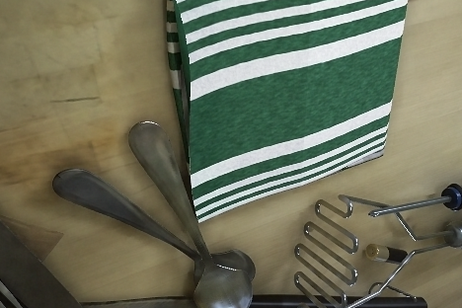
What is the depth gap between the gripper fingertips and the brown paper at pixel [26, 233], along the approach direction only?
1: 0.14 m 2: 0.44 m 3: 0.24 m
Answer:
1
Would a 0.1 m advance of the TCP along its approach vector fall short of the green striped towel at pixel [263, 112]?
1: No 2: Yes
Answer:
2
Let me know if the spot at [101, 85] or the spoon at pixel [226, 287] is nearer to the fingertips.
1: the spot at [101, 85] 2: the spoon at pixel [226, 287]
Answer:
1
